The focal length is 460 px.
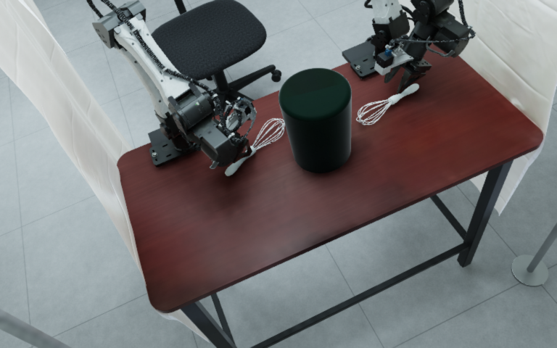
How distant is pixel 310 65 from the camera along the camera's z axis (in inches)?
97.83

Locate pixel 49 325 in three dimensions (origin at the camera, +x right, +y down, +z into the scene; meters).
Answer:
(-0.908, 0.600, 1.844)

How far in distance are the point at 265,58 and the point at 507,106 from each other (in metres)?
1.609

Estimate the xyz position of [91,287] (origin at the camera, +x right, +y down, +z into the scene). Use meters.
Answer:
(-0.769, 0.467, 1.913)

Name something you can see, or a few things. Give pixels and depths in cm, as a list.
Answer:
- dark green cylinder (327, 136): 103.6 cm
- white whisk (229, 170): 118.5 cm

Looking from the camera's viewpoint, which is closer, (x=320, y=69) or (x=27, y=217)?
(x=320, y=69)

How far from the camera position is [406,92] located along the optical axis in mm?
1244

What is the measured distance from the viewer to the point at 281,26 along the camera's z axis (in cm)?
271.9

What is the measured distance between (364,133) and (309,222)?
0.976ft

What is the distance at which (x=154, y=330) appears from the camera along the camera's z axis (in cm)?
176.4

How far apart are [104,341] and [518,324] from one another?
149.4 cm

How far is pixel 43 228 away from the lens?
212.9 centimetres

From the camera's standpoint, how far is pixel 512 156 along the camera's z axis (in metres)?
1.099

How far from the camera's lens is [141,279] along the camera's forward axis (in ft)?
6.229

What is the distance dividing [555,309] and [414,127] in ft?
3.013

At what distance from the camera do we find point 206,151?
3.289 ft

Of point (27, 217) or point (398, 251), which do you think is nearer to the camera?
point (398, 251)

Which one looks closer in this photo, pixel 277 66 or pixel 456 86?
pixel 456 86
